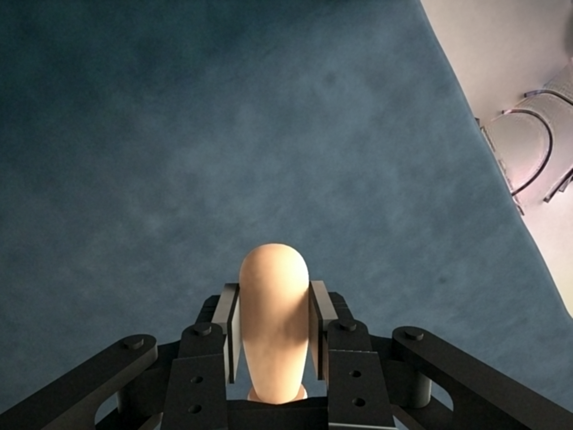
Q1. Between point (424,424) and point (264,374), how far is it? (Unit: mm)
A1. I'd say 64 millimetres.

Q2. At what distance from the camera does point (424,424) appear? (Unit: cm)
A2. Its depth is about 9.8 centimetres.

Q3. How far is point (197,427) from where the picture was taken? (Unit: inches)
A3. Somewhere near 2.6 inches.

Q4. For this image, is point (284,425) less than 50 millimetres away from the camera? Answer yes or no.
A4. No

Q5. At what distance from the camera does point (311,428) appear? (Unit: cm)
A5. It's about 7.3 centimetres away.

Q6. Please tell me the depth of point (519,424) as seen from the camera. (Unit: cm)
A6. Somewhere near 7.3 centimetres.

